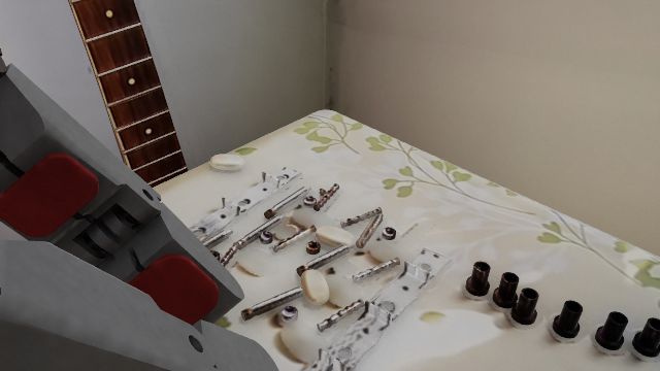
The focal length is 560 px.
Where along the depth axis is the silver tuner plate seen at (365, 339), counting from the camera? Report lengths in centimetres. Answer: 24.1
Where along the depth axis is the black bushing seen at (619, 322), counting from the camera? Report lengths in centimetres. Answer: 24.2
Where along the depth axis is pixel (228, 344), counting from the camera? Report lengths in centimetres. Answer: 18.1
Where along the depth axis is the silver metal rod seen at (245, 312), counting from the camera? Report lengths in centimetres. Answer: 24.8
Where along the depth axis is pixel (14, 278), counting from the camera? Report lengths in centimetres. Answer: 10.7
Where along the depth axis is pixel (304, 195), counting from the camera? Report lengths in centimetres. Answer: 32.7
